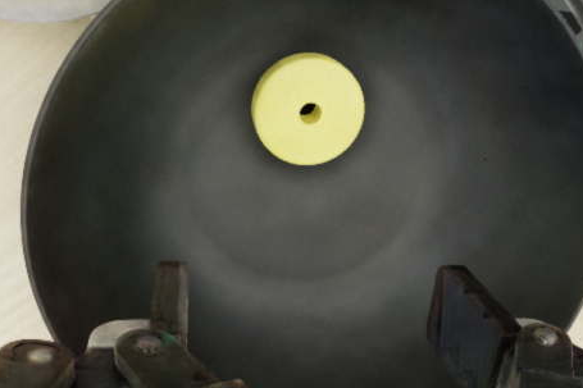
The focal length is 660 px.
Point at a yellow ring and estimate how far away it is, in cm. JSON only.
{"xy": [333, 118], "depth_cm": 21.5}
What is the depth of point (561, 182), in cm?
19.2
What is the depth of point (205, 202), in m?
0.236
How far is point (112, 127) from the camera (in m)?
0.210
